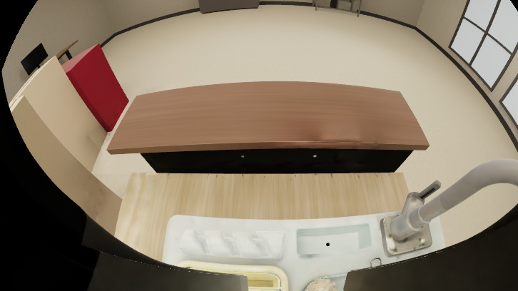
Is the yellow dish rack at pixel column 260, row 283 less than 0.1 m from where the fingers end?
Answer: no
Is the grey faucet less than 0.3 m from where the fingers end?
Answer: yes
Is the spot at column 212, row 240 less than 0.3 m from where the fingers end?
Answer: yes
Is the spot at column 241, row 237 less than 0.3 m from where the fingers end?
Answer: yes
